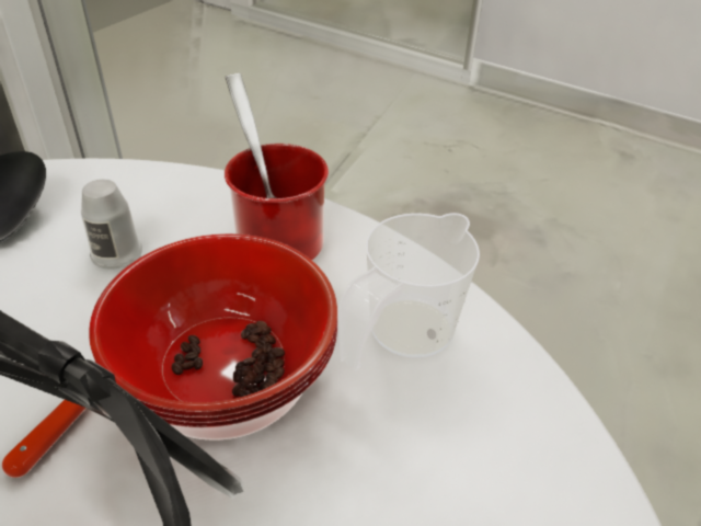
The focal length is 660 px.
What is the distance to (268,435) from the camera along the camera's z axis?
0.450 m

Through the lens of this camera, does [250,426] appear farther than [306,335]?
No

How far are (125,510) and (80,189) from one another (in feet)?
1.201

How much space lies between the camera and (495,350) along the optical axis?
1.689ft

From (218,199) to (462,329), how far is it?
280 mm

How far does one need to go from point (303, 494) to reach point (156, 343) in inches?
6.07

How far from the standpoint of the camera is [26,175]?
0.628 meters

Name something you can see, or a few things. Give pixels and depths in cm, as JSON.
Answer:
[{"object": "red bowl", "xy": [164, 301], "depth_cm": 48.9}, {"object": "clear plastic cup", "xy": [399, 293], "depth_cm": 44.8}, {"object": "red-handled spoon", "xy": [49, 432], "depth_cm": 43.3}, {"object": "utensil", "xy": [239, 99], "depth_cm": 56.7}, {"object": "grey pepper pot", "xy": [96, 201], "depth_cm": 53.3}]

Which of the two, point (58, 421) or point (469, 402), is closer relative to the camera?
point (58, 421)

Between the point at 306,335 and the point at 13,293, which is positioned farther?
the point at 13,293

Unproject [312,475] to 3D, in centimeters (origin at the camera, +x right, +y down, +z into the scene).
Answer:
(-2.5, 13.9, 42.9)

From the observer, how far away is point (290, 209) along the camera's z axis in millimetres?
533

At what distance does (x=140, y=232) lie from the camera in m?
0.611

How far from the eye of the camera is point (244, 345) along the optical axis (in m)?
0.484

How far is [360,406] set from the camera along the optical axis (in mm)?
471

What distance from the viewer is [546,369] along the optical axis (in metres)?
0.501

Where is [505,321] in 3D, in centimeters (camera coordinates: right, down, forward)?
(12.7, 4.8, 53.8)

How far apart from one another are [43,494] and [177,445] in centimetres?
33.3
